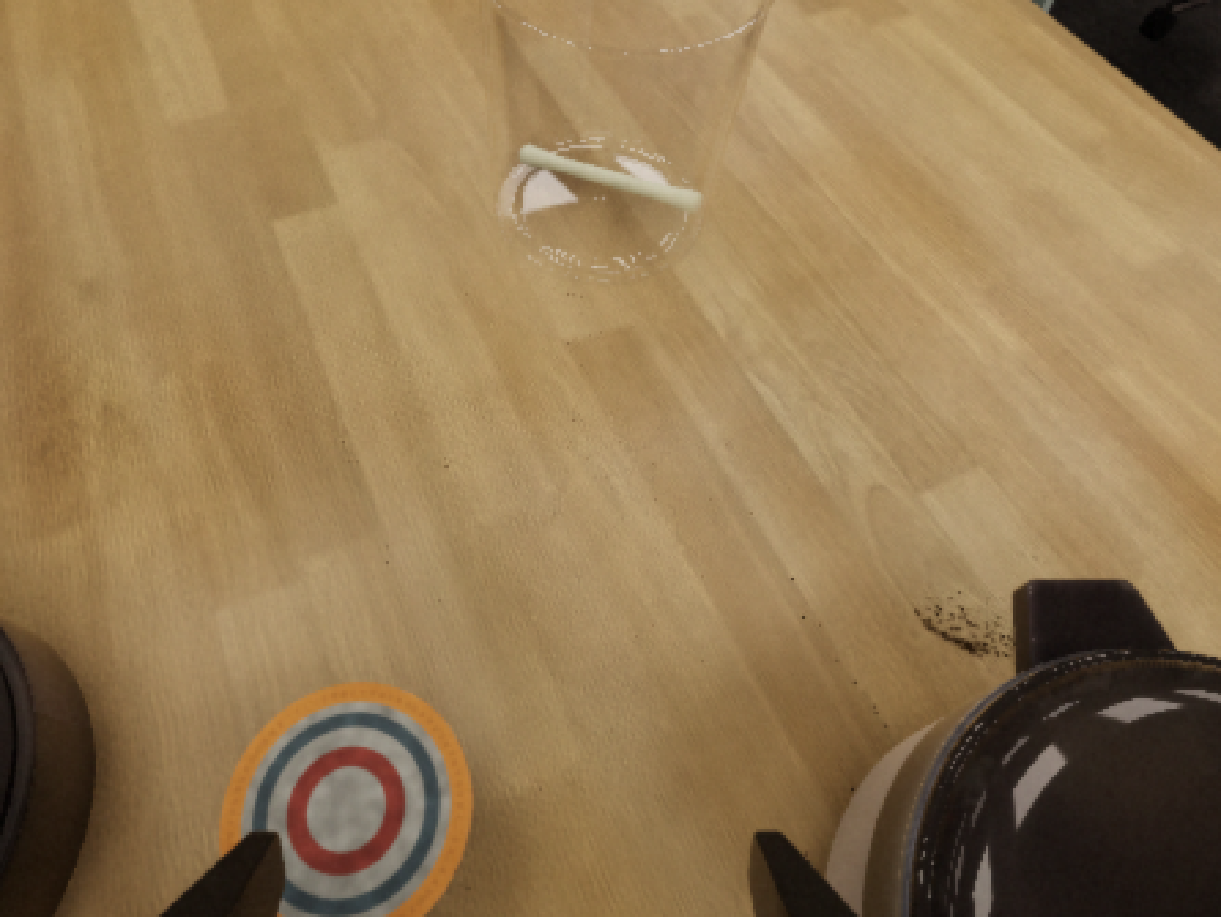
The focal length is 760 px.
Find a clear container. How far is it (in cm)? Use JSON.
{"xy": [611, 86], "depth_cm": 21.1}
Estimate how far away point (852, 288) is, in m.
0.289
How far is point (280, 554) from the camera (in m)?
0.228
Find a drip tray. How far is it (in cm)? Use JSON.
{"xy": [28, 863], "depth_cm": 16.7}
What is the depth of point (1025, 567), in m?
0.235
